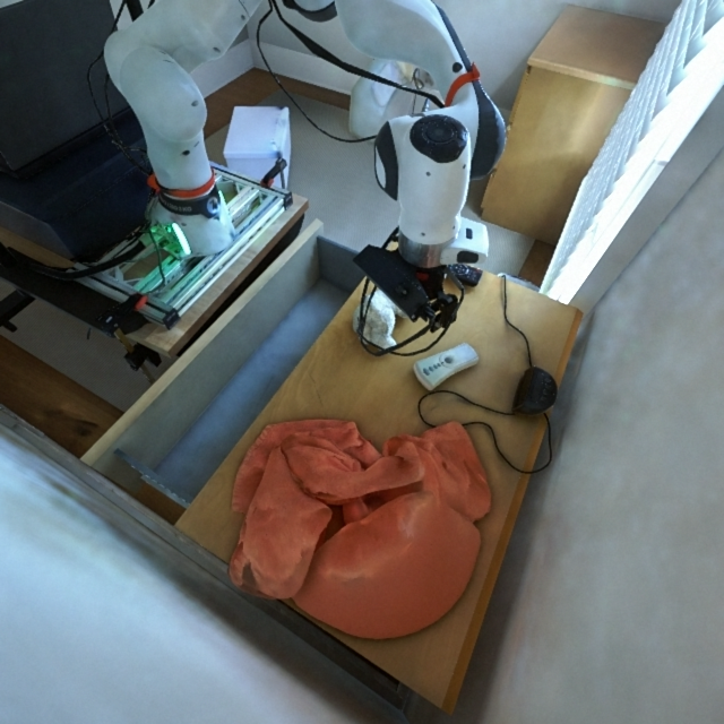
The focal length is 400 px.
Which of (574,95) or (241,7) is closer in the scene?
(241,7)

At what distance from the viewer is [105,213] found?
0.94 meters

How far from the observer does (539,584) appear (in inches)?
22.36

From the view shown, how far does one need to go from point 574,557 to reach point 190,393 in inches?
31.28

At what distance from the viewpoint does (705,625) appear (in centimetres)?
28.0

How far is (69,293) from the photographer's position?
0.89m

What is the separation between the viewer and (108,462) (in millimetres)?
777

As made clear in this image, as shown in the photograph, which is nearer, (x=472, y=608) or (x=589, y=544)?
(x=589, y=544)

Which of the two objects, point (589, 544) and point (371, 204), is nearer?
point (589, 544)

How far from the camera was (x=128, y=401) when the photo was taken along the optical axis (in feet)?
5.19

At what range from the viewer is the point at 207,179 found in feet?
2.77

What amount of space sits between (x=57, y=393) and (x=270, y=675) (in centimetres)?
157.2

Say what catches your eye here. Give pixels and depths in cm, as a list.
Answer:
- white lidded box (247, 136): 218.0 cm
- orange cloth (287, 489): 59.7 cm
- white remote control (459, 355): 80.1 cm
- black corded electronic box (541, 393): 75.2 cm

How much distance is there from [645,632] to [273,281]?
935 millimetres

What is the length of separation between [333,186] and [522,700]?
7.878ft

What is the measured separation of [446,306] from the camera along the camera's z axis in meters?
0.64

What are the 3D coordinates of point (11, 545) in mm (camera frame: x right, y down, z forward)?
(-295, 155, 340)

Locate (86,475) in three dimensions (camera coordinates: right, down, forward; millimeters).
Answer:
(-862, 356, 1262)
